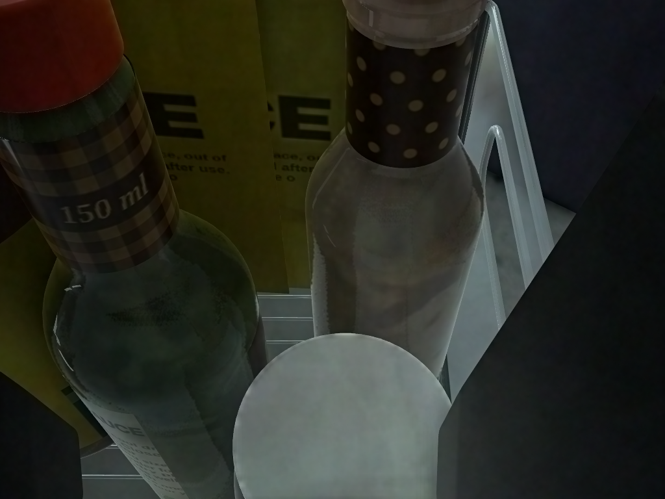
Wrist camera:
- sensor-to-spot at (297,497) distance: 0.121 m.
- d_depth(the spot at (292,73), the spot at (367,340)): 0.036 m.
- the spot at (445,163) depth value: 0.142 m.
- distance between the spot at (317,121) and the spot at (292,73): 0.018 m.
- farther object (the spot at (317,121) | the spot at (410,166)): The spot at (317,121).
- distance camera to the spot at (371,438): 0.128 m.
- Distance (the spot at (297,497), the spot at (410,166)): 0.071 m.
